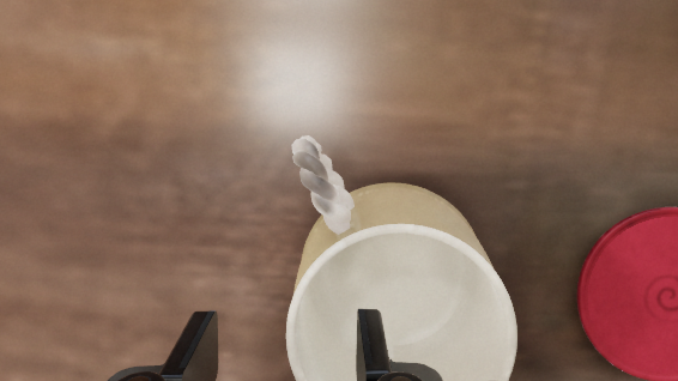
sideways offset of the red round coaster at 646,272 from fingertips (cm; use signs: + is right)	17.0
fingertip-to-spot at 356,194 lateral offset (cm; count right as positive)	2.6
fingertip aim correction toward the spot at 675,227 (cm; count right and down as positive)	(18.3, -1.0)
EE vertical move in image to aim at the spot at 356,194	up
required lateral move for the spot at 651,279	right
sensor-to-red round coaster distance (cm)	24.9
